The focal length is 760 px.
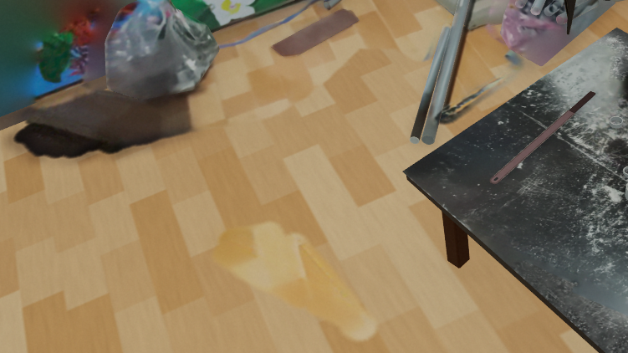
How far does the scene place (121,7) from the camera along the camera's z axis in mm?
1892

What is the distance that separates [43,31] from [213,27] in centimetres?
42.7

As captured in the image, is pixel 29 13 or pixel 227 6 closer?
pixel 29 13

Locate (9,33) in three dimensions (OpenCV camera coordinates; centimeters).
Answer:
(-72.8, -34.3, 183.1)

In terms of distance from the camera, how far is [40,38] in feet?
6.127

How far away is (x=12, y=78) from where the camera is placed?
1.903 metres

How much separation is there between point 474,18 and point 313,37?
401mm

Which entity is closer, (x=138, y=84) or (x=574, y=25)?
(x=574, y=25)

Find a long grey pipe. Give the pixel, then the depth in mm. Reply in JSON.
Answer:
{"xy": [461, 16], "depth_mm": 1831}

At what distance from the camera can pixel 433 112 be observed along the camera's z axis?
1.614 m

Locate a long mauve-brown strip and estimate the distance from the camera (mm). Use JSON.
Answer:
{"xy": [547, 131], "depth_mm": 1243}

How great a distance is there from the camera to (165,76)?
1.865m

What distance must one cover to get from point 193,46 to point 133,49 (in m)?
0.145

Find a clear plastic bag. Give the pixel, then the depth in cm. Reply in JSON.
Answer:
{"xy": [157, 67], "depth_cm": 186.4}

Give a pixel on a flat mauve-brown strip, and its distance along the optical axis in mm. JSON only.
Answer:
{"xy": [348, 18], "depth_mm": 1964}

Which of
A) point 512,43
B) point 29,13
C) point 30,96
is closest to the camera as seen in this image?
point 512,43

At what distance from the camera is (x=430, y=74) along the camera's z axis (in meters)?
1.717

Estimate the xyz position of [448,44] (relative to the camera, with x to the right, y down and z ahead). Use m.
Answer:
(0.310, -0.304, 1.764)

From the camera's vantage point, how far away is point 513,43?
1.701m

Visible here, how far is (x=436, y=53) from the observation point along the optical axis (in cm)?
176.8

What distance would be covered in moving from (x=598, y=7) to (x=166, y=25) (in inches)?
40.03
